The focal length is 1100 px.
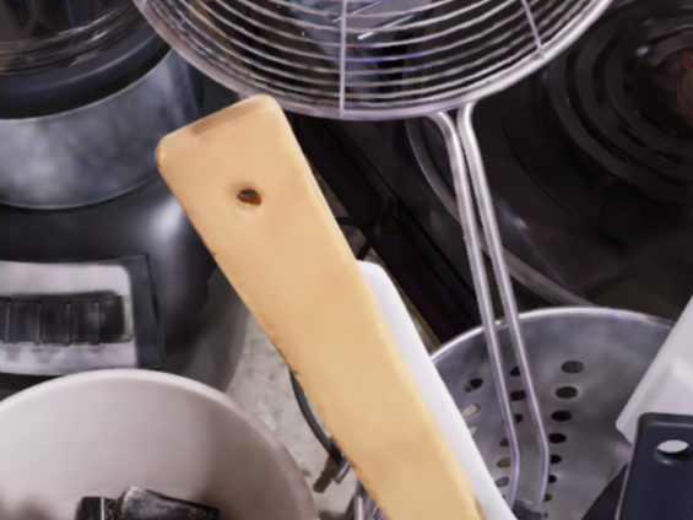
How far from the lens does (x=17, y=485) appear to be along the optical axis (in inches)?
16.75

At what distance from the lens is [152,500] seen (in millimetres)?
436

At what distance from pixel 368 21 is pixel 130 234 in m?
0.200

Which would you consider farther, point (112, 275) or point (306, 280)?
point (112, 275)

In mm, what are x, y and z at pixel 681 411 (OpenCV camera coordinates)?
(87, 39, 296)

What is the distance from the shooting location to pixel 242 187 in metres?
0.218

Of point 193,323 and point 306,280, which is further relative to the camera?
point 193,323

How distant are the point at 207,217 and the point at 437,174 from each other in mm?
251

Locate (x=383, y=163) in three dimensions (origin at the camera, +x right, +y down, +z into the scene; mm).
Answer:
(18, -47, 532)

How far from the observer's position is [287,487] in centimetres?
39.4

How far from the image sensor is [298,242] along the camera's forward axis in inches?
8.90

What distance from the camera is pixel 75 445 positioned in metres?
0.431

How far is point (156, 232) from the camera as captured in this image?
1.438 feet

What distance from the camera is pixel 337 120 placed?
0.565 m

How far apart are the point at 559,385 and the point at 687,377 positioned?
48 millimetres

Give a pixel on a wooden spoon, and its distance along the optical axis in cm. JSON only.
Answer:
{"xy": [366, 406], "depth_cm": 25.1}

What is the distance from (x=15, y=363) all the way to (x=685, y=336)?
0.259 metres

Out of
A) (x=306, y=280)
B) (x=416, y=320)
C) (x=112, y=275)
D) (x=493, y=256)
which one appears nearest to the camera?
(x=306, y=280)
